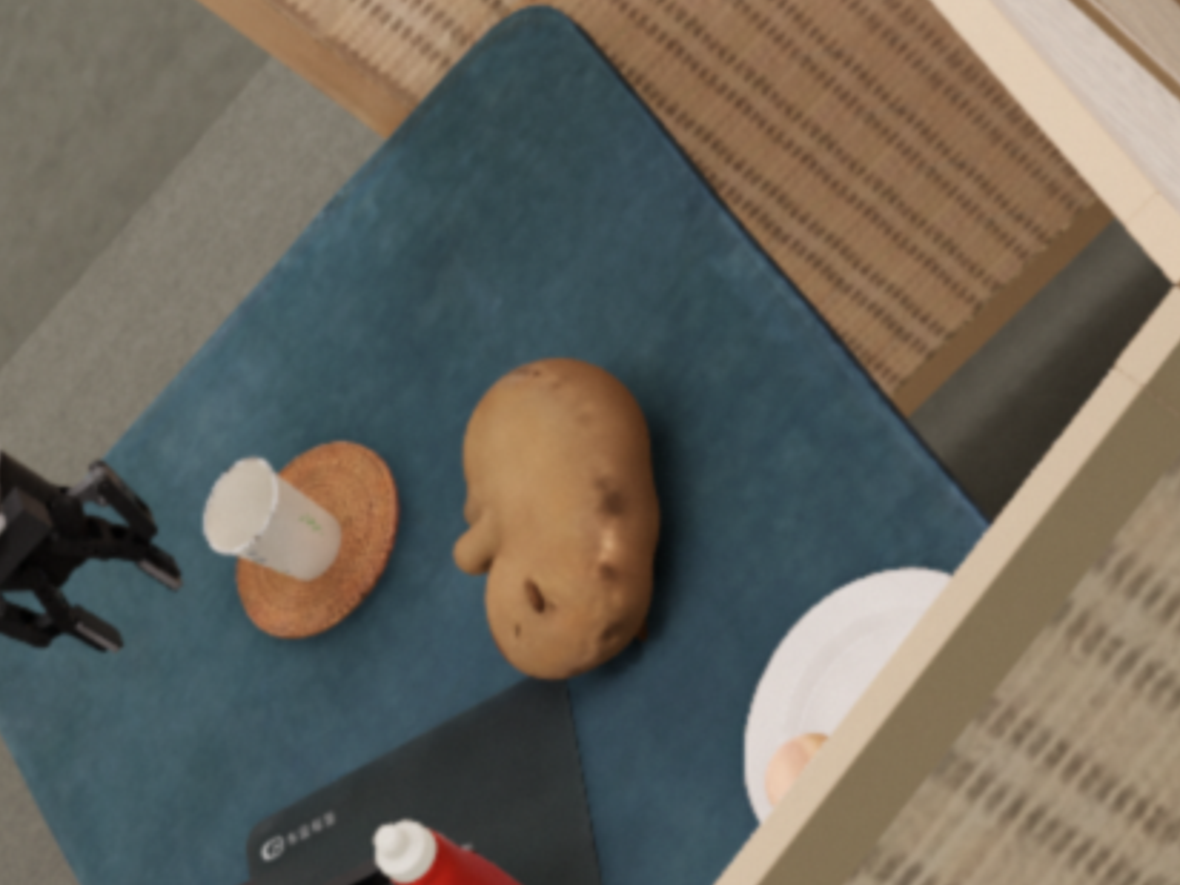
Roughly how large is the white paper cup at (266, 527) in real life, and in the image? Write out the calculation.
Physical size ~ 10.0 cm
Edge pixels: (215, 485), (320, 572)
Size in pixels = sqrt((320 - 215)**2 + (572 - 485)**2) = 136 px
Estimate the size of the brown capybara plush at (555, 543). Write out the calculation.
Physical size ~ 22.1 cm
Edge pixels: (542, 678), (574, 358)
Size in pixels = sqrt((574 - 542)**2 + (678 - 358)**2) = 322 px
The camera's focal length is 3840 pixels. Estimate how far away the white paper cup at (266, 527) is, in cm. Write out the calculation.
Distance = focal length * physical size / size in pixels = 3840 * 10.0 / 136 = 282.4 cm
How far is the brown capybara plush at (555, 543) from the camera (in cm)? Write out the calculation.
Distance = focal length * physical size / size in pixels = 3840 * 22.1 / 322 = 263.6 cm
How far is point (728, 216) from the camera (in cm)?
269.6
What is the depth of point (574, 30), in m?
2.853
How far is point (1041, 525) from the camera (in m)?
1.210
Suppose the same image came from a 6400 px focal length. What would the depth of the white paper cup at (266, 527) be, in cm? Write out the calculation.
Distance = focal length * physical size / size in pixels = 6400 * 10.0 / 136 = 470.6 cm
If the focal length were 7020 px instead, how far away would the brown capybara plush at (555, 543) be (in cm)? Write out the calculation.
Distance = focal length * physical size / size in pixels = 7020 * 22.1 / 322 = 481.8 cm
